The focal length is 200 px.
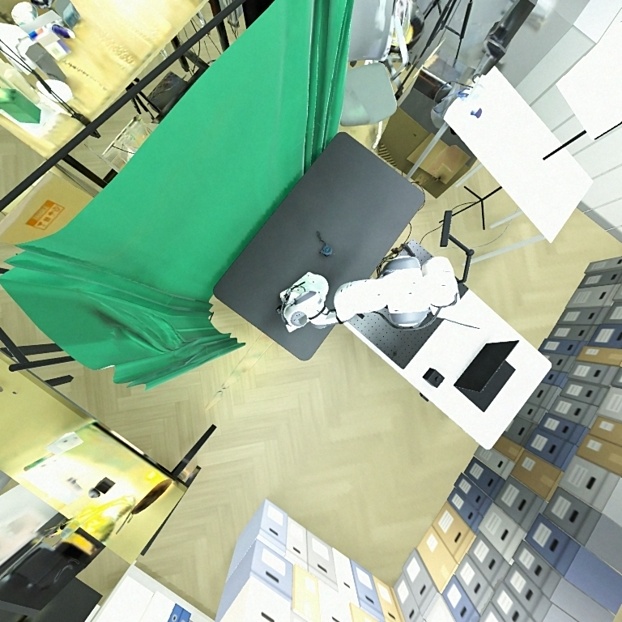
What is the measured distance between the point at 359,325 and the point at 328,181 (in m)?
0.889

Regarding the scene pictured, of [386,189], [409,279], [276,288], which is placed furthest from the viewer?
[386,189]

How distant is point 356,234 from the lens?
47.85 inches

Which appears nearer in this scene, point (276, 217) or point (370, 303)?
point (370, 303)

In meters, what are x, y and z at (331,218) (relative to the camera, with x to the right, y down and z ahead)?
(0.124, -0.559, 1.210)

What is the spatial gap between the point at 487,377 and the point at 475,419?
1.290 ft

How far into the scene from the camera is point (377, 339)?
119.0cm

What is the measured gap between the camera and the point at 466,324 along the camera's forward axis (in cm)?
124.1

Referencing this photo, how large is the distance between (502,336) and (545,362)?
32.4cm

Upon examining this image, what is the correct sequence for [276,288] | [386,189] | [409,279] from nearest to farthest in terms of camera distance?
[409,279]
[276,288]
[386,189]

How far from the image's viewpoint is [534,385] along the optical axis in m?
1.251

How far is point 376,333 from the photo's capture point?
3.910 ft

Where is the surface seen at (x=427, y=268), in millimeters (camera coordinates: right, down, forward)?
(481, -176, 831)

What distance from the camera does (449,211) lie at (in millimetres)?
970

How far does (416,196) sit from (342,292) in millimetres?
1039

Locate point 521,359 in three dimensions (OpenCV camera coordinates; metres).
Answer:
(1.317, 0.301, 1.253)

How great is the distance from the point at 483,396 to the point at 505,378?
185 millimetres

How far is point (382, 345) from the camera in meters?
1.191

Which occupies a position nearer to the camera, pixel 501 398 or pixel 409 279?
pixel 409 279

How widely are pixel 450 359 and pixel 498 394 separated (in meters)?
0.370

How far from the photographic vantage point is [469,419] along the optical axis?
1217 millimetres

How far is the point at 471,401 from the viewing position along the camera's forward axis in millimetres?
1213
